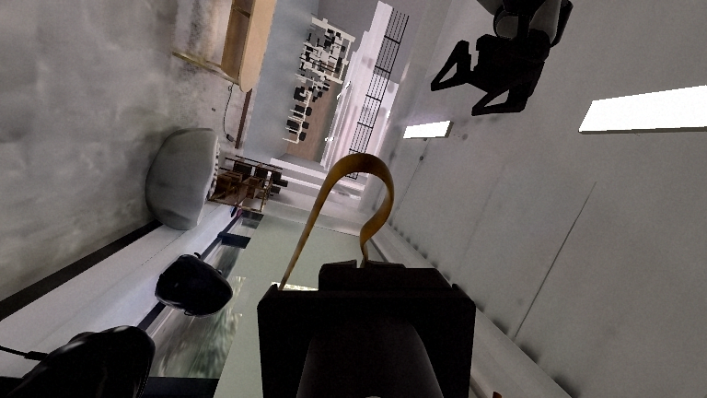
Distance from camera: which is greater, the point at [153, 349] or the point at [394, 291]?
Of the point at [153, 349] and the point at [394, 291], the more remote from the camera is the point at [153, 349].
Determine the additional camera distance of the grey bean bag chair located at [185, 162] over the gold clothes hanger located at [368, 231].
From the viewpoint, the grey bean bag chair located at [185, 162] is farther than the gold clothes hanger located at [368, 231] by approximately 151.8 centimetres.
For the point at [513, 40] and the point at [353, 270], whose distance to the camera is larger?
Of the point at [513, 40] and the point at [353, 270], the more distant from the viewpoint is the point at [513, 40].
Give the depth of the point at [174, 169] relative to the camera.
Looking through the camera, the point at [174, 169] is about 165.6 centimetres away.
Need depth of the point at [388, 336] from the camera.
From the lens, the point at [388, 336] is about 8.6 centimetres away.
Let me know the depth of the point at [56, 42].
The depth of the point at [56, 42] is 88.5 centimetres.
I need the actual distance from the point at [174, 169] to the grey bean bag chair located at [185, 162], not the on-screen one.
A straight line from the point at [174, 169] to the grey bean bag chair located at [185, 162] would be 9.0 centimetres long.
